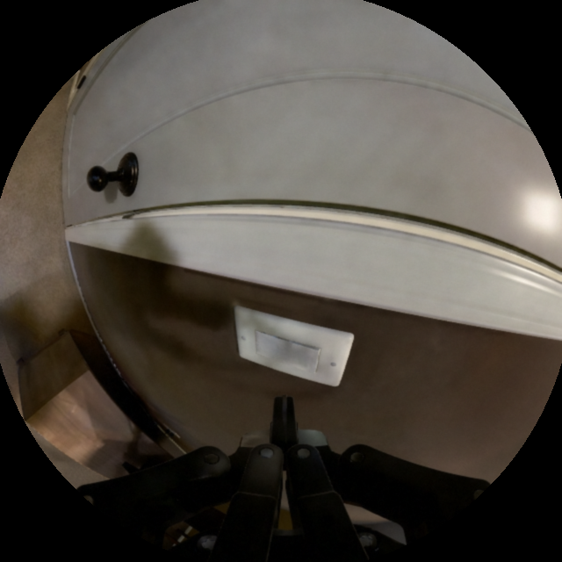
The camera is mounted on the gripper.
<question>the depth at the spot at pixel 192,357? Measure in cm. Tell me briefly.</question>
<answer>I'd estimate 29.0 cm.</answer>
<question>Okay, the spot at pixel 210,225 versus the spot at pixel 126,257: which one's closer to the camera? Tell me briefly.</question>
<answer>It's the spot at pixel 210,225.</answer>
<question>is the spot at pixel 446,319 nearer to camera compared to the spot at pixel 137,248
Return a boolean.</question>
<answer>true</answer>
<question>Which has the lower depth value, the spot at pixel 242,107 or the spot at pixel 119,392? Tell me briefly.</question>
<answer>The spot at pixel 242,107 is nearer the lens.</answer>
